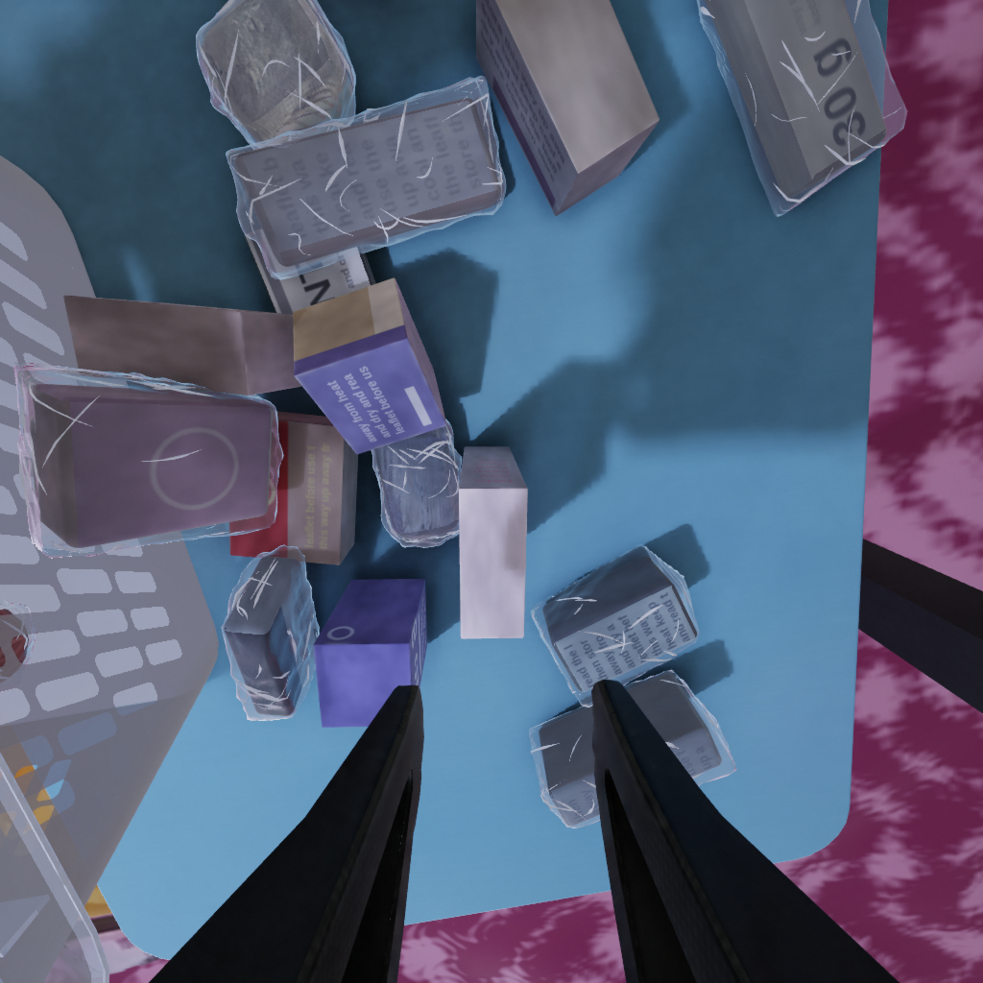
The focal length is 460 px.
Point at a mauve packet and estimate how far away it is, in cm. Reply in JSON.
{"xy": [184, 441], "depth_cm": 13.0}
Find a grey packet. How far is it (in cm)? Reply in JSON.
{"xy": [435, 144], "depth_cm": 15.1}
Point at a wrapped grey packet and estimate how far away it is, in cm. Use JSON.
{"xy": [817, 65], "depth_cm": 15.0}
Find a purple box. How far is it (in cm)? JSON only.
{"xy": [351, 683], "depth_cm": 16.4}
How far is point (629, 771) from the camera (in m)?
0.07
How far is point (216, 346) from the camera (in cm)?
13.5
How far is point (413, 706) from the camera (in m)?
0.09
